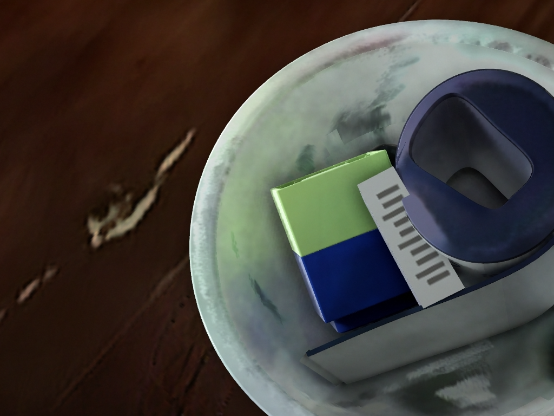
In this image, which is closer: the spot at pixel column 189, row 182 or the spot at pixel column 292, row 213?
The spot at pixel column 292, row 213.

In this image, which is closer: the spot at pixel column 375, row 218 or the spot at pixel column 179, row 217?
The spot at pixel column 375, row 218.

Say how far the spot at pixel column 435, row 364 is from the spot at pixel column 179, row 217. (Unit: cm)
9.3 cm.

